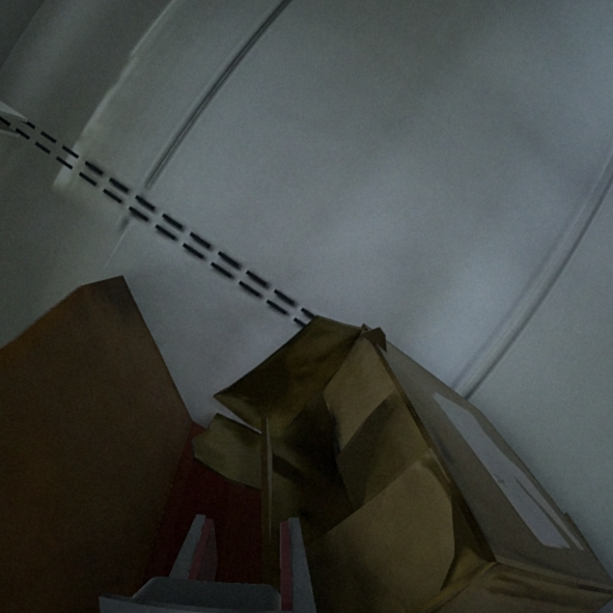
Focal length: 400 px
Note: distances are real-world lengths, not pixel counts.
From the point at (408,566), how far is the point at (591,365)?
=> 0.205 metres
Estimate the camera's range to the point at (240,281).
=> 0.290 metres
Give the depth of the point at (335,161) relative to the camera.
=> 0.272 metres
